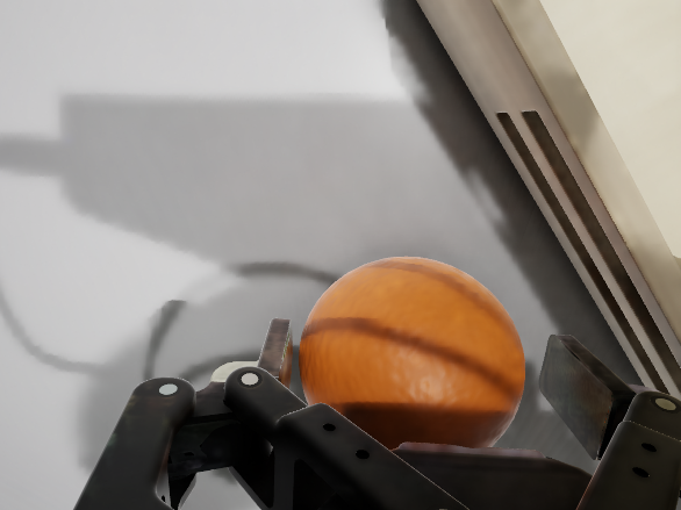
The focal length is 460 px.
- How far ahead of the fingertips, along the gripper's axis, is the point at (460, 103)? (in m)
- Approximately 0.019 m.
- Determine whether the gripper is lined up with the point at (460, 103) to a tolerance of 0.05 m. Reply YES or NO.
- NO
- How far does the point at (179, 110) lie from the point of view of this shot? (in m)
- Estimated at 0.165 m.
- Work out how far left or right the point at (179, 110) is from the claw. (in m)
- 0.085 m left, approximately.
